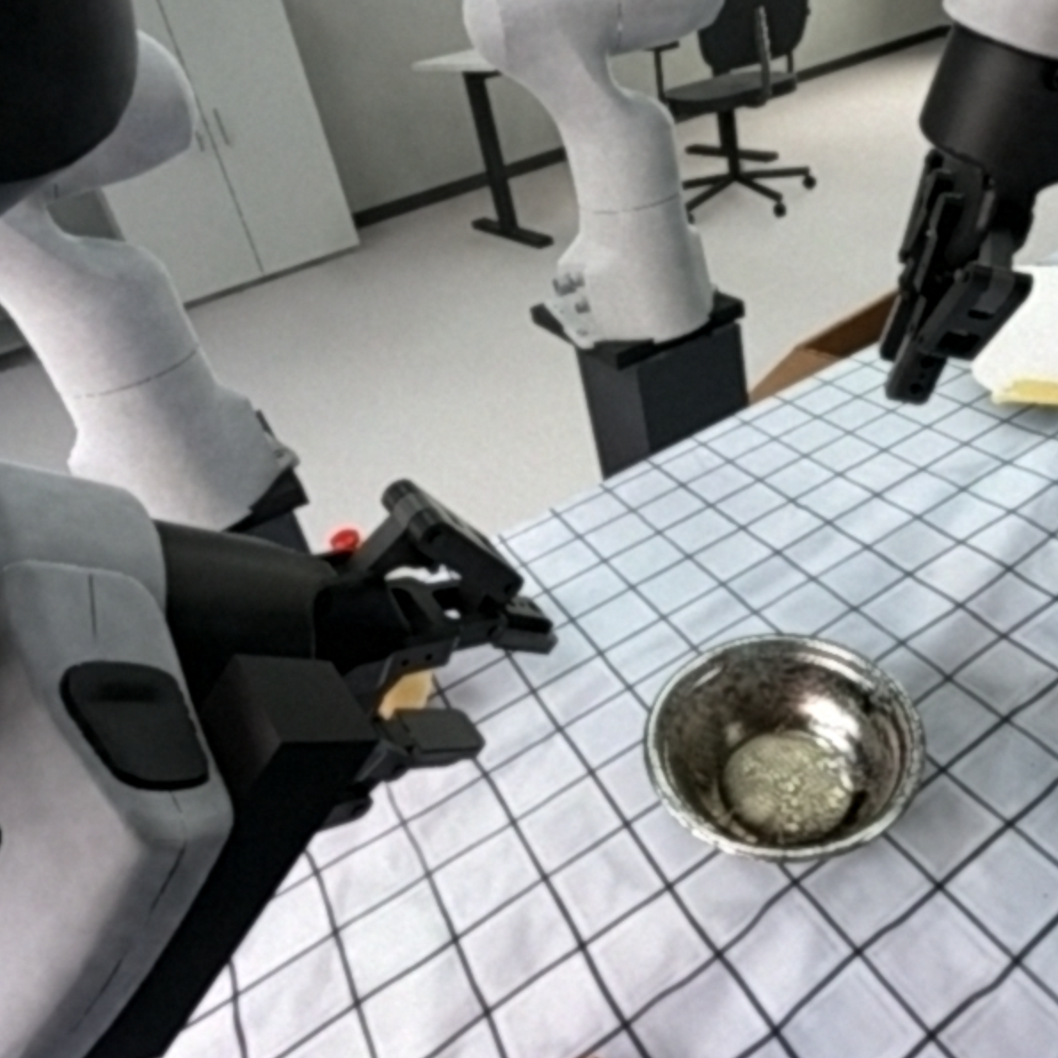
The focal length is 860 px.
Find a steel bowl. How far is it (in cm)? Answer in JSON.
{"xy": [795, 745], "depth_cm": 45.5}
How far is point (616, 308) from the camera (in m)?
0.90
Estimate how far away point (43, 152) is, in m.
0.15
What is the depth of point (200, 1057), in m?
0.37
